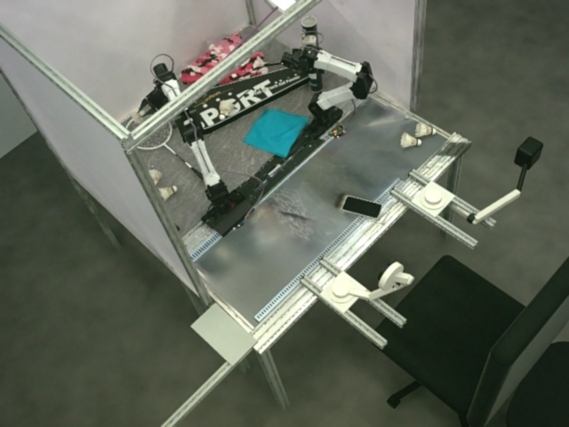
**At what distance from the camera does point (322, 71) appear, in m? Answer in JSON.**
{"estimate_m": 2.77}

**Need depth of point (294, 215) from the camera. Answer in m. Answer in JSON.**
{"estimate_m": 2.69}

**What's the distance from my viewpoint to the phone at (351, 203), in m? Answer in JSON.**
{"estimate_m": 2.68}

**How far does the teal cloth at (278, 129) lie from the point of view of this shot, in m? Answer in JSON.**
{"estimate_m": 2.95}

**I need the depth offset of point (6, 174) relative to point (60, 77), please. Answer in m. Answer in JSON.**
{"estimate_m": 2.17}

**From this vantage point, how far off is point (225, 294), in m? Answer in JSON.**
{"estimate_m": 2.53}

**I'm trying to tell which is farther from the camera, point (10, 414) or point (412, 194). Answer in JSON.**
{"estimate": "point (10, 414)"}

**How much is the distance from point (10, 414) to point (60, 77), in m? Answer in JSON.**
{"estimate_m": 2.01}

